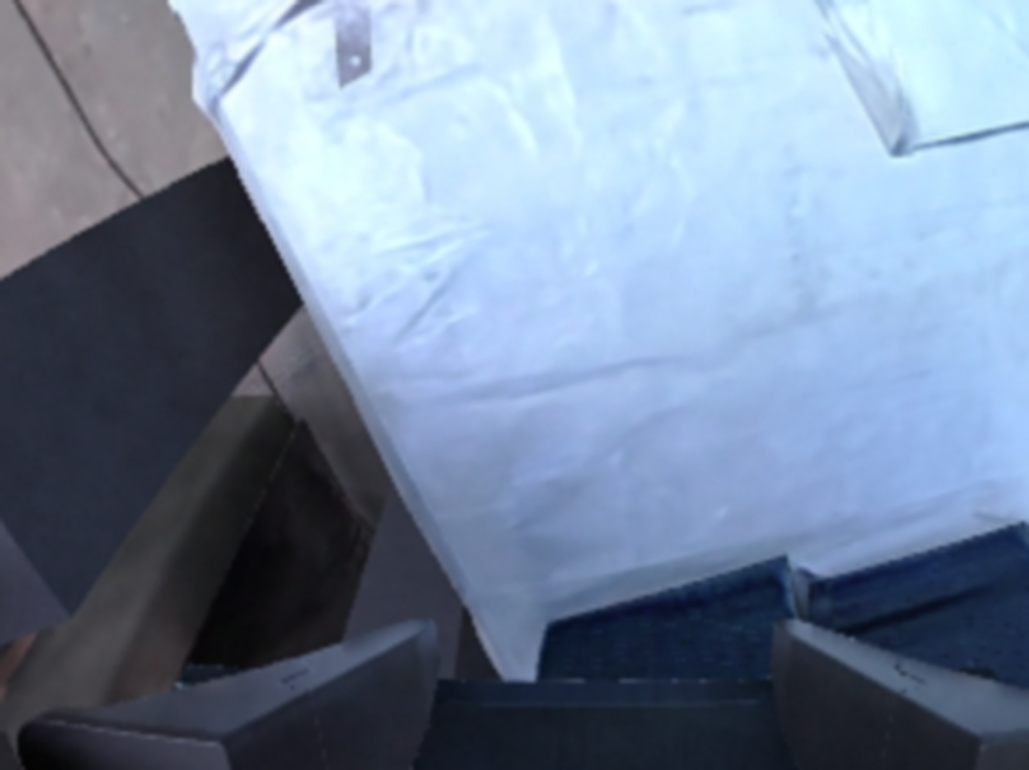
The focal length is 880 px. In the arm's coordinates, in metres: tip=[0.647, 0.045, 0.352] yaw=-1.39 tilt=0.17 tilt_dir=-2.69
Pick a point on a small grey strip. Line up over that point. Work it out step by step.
Small grey strip: pixel (355, 43)
Spot straight below the gripper: (578, 211)
Offset right in the image ≈ -0.112 m
Offset up in the image ≈ 0.095 m
Image right, in the arm's axes = (cos(yaw), sin(yaw)) = (cos(-1.39), sin(-1.39)) = (0.180, -0.984)
Image up, in the arm's axes = (-sin(yaw), cos(yaw)) = (0.984, 0.180)
Move = offset right × image right + offset up × image up = -0.112 × (0.180, -0.984) + 0.095 × (0.984, 0.180) = (0.073, 0.127) m
New position = tip + move = (0.647, 0.045) + (0.073, 0.127) = (0.720, 0.172) m
Length of the move = √(0.073² + 0.127²) = 0.146 m
Lined up before the move (within 0.02 m)? 0.146 ≥ 0.02, so no
